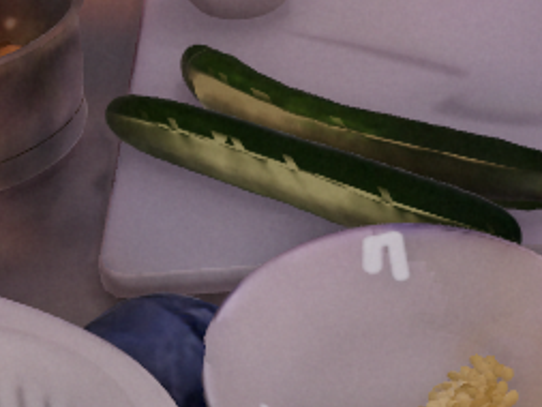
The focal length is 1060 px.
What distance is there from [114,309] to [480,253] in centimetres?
18.1

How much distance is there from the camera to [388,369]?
50.7 cm

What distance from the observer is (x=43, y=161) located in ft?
2.230

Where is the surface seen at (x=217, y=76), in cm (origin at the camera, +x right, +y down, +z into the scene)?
(-3.4, -8.1, 68.5)

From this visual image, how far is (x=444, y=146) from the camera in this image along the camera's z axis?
0.594 metres

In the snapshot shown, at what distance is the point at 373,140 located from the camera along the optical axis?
61.5cm

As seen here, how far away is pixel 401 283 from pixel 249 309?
0.265 feet

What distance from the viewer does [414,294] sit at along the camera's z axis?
0.527 meters

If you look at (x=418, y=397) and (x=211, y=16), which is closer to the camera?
(x=418, y=397)

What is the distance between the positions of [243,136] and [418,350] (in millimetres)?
173

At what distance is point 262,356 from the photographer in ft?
1.617

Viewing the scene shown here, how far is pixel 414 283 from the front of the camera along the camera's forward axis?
52.9 centimetres

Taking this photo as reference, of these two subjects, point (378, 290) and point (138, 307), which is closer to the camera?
point (138, 307)

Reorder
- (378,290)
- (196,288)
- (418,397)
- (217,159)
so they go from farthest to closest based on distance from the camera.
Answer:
(217,159) → (196,288) → (378,290) → (418,397)

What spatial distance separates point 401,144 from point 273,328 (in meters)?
0.156

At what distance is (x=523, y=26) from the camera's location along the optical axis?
0.783 metres

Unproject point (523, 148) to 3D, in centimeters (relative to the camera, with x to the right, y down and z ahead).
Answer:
(14.0, -3.1, 58.1)
